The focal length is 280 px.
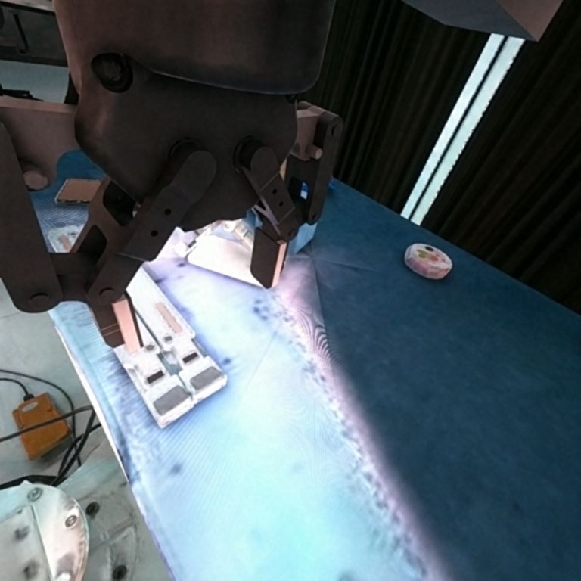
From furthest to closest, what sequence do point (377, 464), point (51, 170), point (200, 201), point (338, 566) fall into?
point (377, 464), point (338, 566), point (200, 201), point (51, 170)

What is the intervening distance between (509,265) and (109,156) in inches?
37.69

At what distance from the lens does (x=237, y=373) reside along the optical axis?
255 millimetres

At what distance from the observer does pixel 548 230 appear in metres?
0.692

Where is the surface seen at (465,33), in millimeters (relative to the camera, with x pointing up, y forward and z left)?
(539, 584, -368)

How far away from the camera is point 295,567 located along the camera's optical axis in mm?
170

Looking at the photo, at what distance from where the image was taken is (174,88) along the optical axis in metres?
0.080

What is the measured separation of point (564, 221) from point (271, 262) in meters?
0.850

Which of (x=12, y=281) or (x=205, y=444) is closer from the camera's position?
(x=12, y=281)

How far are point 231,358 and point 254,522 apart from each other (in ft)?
0.409

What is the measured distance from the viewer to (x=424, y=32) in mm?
635

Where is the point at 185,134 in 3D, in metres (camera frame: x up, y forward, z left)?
(0.050, 0.090, 0.034)

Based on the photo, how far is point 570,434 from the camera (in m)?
0.281

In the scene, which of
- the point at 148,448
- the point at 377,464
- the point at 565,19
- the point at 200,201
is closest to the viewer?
the point at 200,201

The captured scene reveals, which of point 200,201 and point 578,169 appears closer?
point 200,201

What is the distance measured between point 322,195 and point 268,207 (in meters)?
0.045

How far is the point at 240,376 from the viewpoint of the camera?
253 mm

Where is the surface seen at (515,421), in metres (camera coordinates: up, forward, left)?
(-0.131, 0.279, -0.225)

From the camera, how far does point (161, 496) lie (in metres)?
0.181

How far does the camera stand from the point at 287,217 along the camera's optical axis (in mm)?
150

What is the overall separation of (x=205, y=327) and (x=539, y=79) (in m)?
0.794

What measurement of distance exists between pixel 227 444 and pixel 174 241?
269mm
